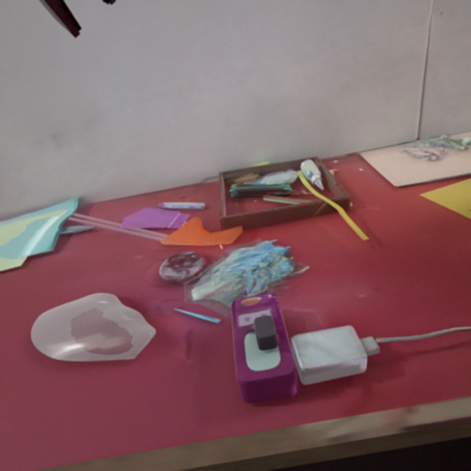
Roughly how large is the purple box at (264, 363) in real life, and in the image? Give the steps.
Real span: about 10.4 cm
Endpoints: (252, 296), (271, 400)
Span in the image = sqrt((271 - 252)^2 + (400 - 296)^2) = 106 px
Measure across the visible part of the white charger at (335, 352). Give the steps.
Real span: about 4.3 cm
Endpoints: (331, 328), (341, 377)
Span in the image = sqrt((341 - 331)^2 + (377 - 328)^2) = 50 px
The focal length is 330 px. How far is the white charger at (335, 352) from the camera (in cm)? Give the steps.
Distance = focal length * real span / span in the image = 330 * 4.3 / 50 = 28.4 cm
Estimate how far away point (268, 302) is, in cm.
34.3
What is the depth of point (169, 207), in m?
0.670
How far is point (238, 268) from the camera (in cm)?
43.9
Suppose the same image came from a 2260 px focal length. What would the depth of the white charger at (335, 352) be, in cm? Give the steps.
Distance = focal length * real span / span in the image = 2260 * 4.3 / 50 = 194.4 cm
